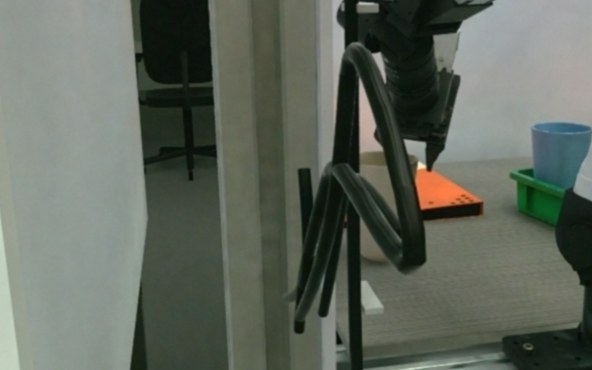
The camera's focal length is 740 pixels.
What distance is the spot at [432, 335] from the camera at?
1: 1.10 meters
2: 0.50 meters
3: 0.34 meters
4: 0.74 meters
4: 0.74 meters
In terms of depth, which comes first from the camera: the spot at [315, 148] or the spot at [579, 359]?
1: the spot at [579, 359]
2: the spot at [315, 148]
2: the spot at [315, 148]
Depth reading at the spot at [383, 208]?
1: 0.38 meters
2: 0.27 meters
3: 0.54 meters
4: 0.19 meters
4: 0.19 meters
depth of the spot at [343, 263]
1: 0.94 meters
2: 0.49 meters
1: 0.94 meters
